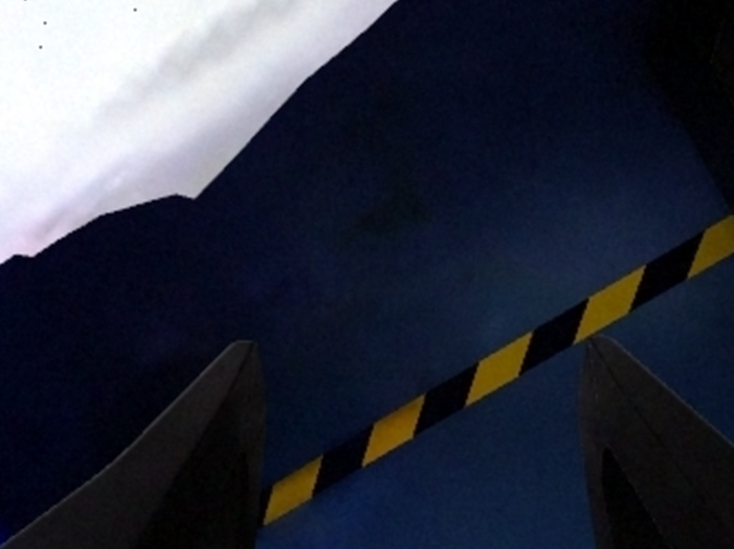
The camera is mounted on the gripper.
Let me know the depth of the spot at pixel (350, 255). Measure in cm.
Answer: 107.3 cm.
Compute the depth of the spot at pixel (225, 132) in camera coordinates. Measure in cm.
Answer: 24.2 cm.
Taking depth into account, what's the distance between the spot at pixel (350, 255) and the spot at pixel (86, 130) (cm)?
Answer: 84.5 cm.
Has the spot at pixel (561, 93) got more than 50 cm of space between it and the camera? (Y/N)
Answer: Y.
